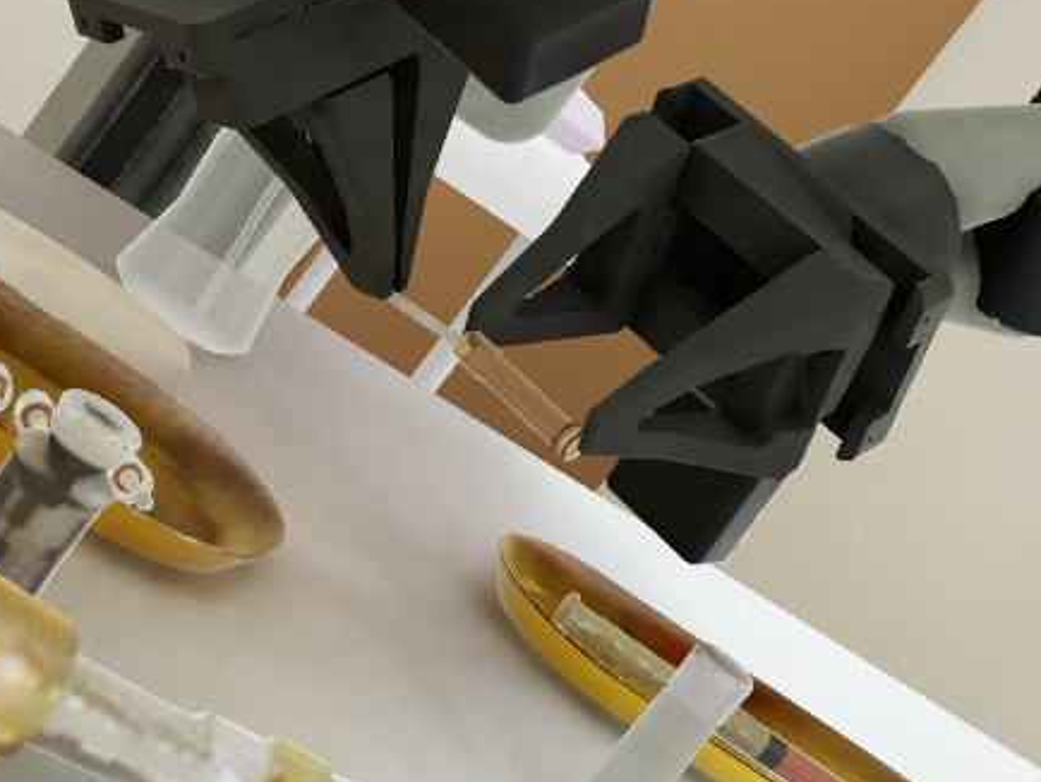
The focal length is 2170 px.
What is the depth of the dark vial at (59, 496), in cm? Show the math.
Physical size: about 2.0 cm
Edges: (7, 460), (94, 520)
Size in pixels = sqrt((94 - 7)^2 + (520 - 460)^2) = 106 px
Depth = focal length * physical size / size in pixels = 2170 * 2.0 / 106 = 40.9 cm
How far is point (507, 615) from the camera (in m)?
0.641
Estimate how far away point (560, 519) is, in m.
0.780
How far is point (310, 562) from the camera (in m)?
0.568
